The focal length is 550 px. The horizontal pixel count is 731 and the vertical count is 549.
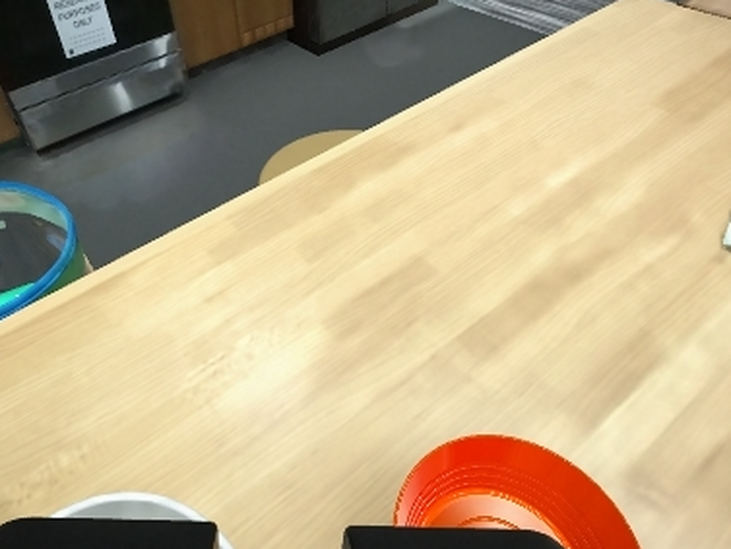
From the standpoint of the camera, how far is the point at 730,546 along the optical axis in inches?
14.03

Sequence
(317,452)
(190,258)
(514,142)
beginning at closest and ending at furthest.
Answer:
(317,452) < (190,258) < (514,142)

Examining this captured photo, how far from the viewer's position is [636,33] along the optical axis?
78.3 cm

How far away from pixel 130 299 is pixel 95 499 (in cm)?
33.3

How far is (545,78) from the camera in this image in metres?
0.705

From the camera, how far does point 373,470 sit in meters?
0.369

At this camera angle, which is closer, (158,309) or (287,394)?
(287,394)

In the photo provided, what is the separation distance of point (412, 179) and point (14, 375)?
0.402m

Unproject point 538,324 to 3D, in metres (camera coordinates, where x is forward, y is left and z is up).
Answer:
(0.454, -0.128, -0.038)

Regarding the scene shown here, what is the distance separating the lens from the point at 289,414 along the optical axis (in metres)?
0.391

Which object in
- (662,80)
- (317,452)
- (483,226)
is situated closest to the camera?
(317,452)

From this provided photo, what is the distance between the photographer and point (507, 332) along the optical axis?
44.8cm

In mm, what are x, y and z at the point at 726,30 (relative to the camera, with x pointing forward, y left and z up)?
(788, -460, 320)

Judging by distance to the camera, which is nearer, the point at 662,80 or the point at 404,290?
the point at 404,290

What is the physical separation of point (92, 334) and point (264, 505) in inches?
7.89

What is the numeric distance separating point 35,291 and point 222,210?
20.2cm

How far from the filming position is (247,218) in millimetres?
524

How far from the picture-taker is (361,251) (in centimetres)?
50.0

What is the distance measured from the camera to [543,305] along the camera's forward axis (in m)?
0.467

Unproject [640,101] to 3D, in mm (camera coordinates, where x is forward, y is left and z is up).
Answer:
(670, -303, 196)

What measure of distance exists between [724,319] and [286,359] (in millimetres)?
330

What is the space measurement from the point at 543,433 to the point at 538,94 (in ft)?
1.428

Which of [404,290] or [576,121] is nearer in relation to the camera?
[404,290]
